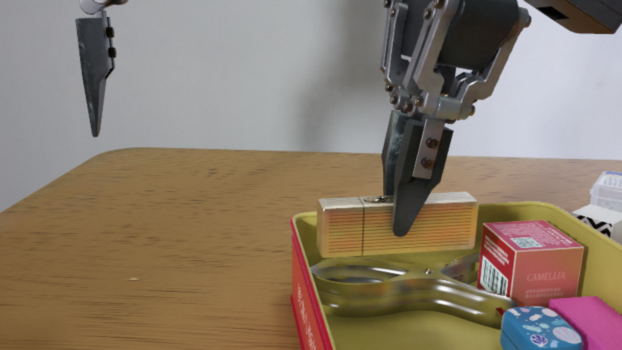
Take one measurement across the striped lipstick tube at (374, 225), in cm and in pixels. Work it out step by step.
True span ~ 8.5 cm
Opposite edges: (316, 228), (476, 220)
Span in the image = sqrt((476 - 316)**2 + (228 - 220)**2) = 160 px
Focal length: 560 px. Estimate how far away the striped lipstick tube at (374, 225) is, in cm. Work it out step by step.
Distance = focal length * true span / span in the image = 560 * 8.5 / 160 = 29.8 cm
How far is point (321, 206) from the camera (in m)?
0.288
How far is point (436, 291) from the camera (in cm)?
34.0
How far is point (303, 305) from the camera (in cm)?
30.3
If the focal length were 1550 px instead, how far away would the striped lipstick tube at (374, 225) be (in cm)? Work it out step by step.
Distance = focal length * true span / span in the image = 1550 * 8.5 / 160 = 82.3 cm
